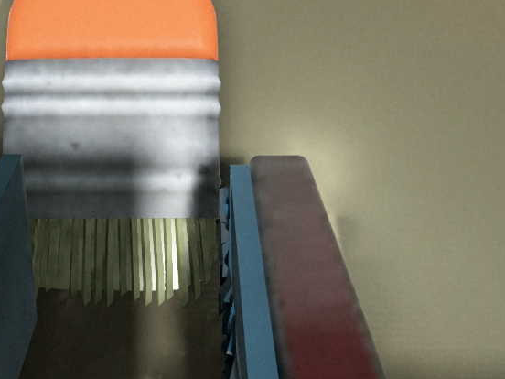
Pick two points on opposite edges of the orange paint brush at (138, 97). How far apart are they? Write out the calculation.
True size ~ 3.4 cm
Edge pixels: (3, 97), (218, 97)
Apparent size = 218 - 3 = 215 px
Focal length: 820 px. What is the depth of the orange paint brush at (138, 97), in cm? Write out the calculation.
Distance from the camera = focal length * true size / apparent size = 820 * 3.4 / 215 = 13.0 cm
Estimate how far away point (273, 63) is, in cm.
14.3
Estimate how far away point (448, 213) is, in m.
0.132
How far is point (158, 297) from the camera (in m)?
0.126
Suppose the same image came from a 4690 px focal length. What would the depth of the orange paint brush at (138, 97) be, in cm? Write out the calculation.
Distance from the camera = focal length * true size / apparent size = 4690 * 3.4 / 215 = 74.2 cm
